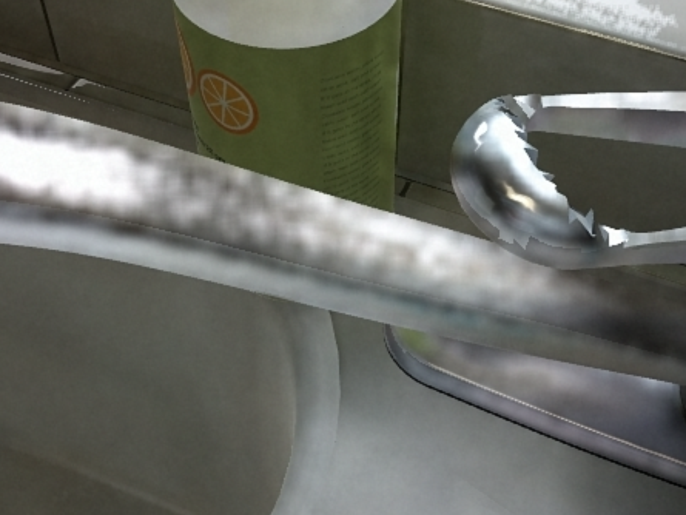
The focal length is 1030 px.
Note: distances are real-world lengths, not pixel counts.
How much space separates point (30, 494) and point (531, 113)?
0.496m

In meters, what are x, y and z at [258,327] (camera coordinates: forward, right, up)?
(0.403, -0.033, -0.027)

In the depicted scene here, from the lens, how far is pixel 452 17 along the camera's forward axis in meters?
0.341

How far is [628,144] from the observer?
0.348 metres

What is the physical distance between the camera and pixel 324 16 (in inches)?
10.49

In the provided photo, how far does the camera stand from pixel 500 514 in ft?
1.020

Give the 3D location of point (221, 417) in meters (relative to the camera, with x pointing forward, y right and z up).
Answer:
(0.490, -0.058, -0.076)

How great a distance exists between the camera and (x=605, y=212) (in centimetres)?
37.5

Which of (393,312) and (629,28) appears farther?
(629,28)

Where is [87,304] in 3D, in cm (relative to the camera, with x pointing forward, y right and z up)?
(48.1, -11.8, -2.2)

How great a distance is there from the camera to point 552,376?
32.8cm

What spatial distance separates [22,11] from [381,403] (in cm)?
22.7

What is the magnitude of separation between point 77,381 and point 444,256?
1.178ft

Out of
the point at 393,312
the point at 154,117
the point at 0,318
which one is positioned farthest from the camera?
the point at 0,318

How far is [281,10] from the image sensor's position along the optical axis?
26.4 centimetres

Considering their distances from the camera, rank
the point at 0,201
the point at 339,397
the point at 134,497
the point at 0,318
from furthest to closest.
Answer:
the point at 134,497 > the point at 0,318 > the point at 339,397 > the point at 0,201

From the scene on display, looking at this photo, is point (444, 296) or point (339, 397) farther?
point (339, 397)

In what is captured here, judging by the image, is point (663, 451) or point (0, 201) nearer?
point (0, 201)

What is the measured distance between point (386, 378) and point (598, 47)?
0.128 m

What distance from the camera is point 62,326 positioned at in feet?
1.651

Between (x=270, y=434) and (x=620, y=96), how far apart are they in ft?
0.945

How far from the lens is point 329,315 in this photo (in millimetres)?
359

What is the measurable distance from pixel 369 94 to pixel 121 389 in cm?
27.9
